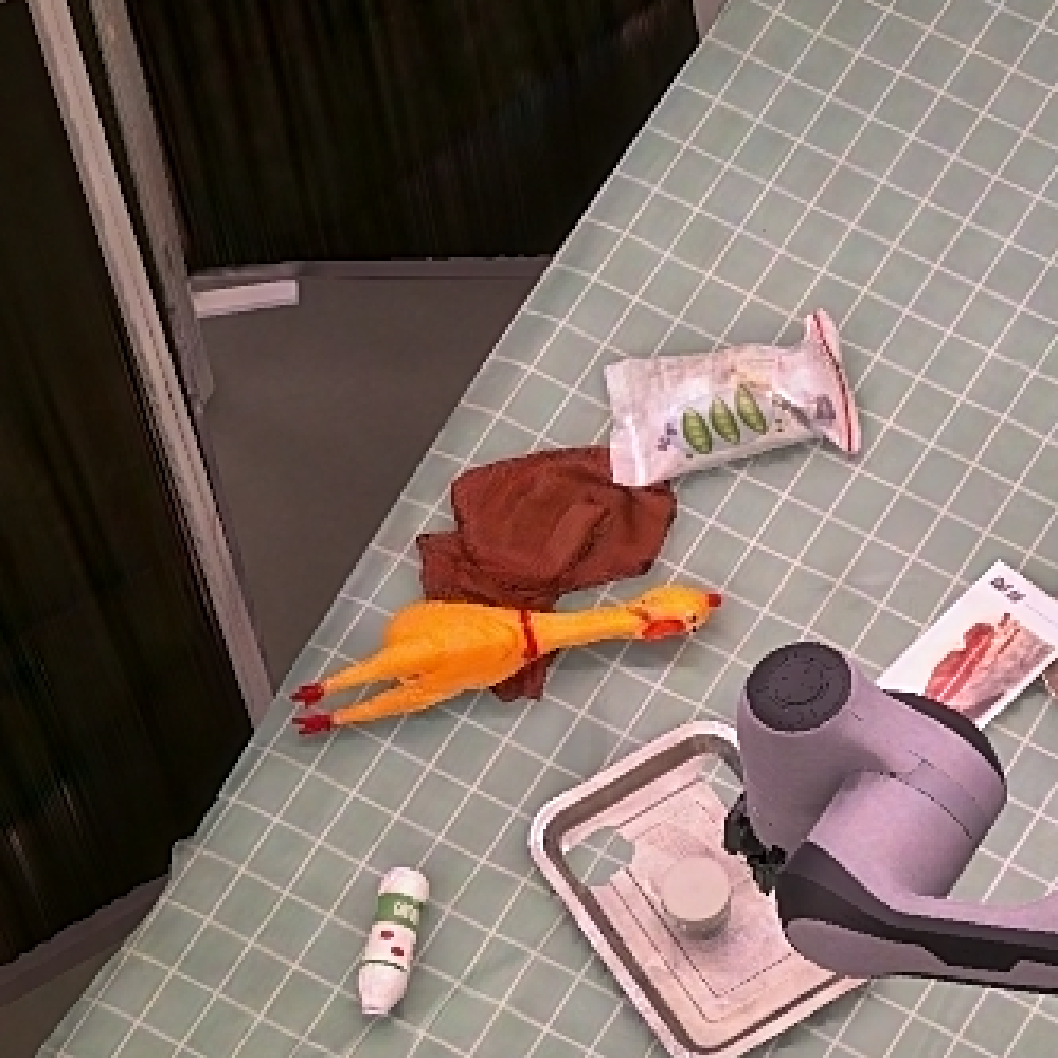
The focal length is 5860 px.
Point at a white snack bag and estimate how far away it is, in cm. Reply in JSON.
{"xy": [671, 392], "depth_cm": 452.7}
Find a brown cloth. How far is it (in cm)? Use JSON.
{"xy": [576, 544], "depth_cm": 448.7}
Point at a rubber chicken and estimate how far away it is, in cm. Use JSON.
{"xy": [487, 646], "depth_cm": 439.6}
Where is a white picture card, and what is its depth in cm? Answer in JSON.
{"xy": [973, 678], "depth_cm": 444.0}
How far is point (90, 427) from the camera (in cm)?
433.7
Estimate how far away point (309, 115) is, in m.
5.005
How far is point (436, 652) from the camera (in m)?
4.387
